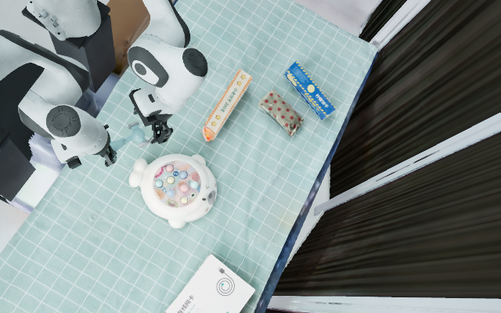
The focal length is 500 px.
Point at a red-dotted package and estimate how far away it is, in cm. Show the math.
Position in the image: (286, 113)
Edge pixels: (263, 96), (298, 128)
Span in the image = sqrt((298 - 263)^2 + (128 - 96)^2) = 47 px
Actual span: about 15.4 cm
Distance from the camera = focal length * actual span / span in the image = 500 * 15.4 / 47 = 163.8 cm
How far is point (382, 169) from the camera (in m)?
1.705
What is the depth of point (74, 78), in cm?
110.3
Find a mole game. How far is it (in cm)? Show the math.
Position in the image: (176, 187)
Edge pixels: (147, 205), (204, 159)
Span in the image = sqrt((204 - 147)^2 + (205 - 159)^2) = 73 px
Actual span: about 21.9 cm
Distance from the camera = focal length * actual span / span in the image = 500 * 21.9 / 73 = 150.0 cm
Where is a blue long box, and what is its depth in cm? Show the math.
Position in the image: (296, 73)
Edge pixels: (289, 67), (329, 115)
Span in the image = sqrt((329 - 289)^2 + (115 - 67)^2) = 62 px
Actual span: about 20.6 cm
Distance from the camera = focal length * actual span / span in the image = 500 * 20.6 / 62 = 166.1 cm
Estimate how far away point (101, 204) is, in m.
1.445
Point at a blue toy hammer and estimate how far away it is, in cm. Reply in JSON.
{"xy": [135, 134], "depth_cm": 138.9}
